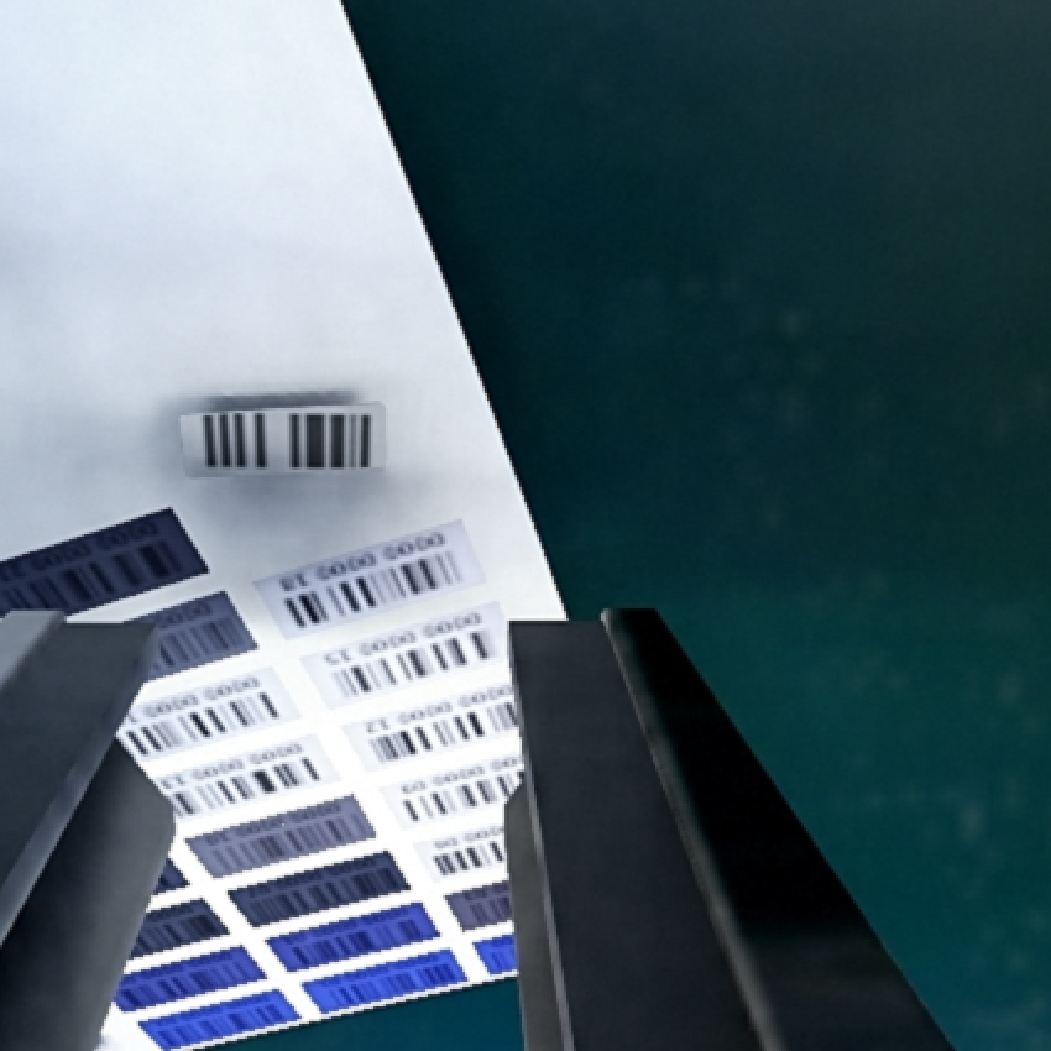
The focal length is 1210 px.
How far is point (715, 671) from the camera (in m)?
0.13
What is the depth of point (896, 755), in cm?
14.3
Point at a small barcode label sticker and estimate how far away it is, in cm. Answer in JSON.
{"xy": [218, 446], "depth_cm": 10.6}
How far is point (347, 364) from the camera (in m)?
0.11
